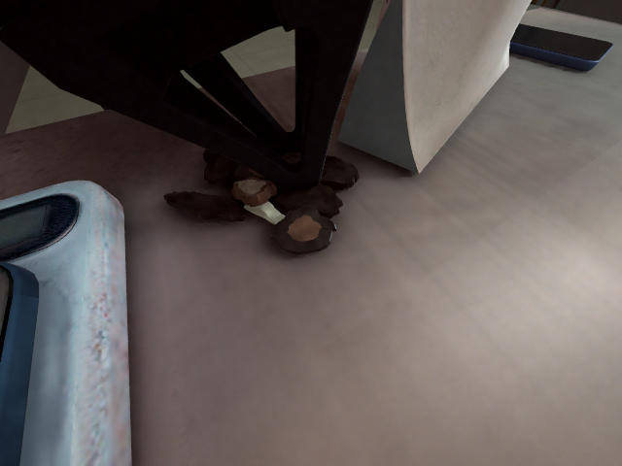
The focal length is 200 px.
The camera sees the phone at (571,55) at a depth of 7 inches.
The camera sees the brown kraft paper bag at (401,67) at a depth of 3 inches.
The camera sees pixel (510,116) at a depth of 6 inches.
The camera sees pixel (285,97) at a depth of 6 inches.
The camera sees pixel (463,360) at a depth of 3 inches.
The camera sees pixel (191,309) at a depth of 3 inches.
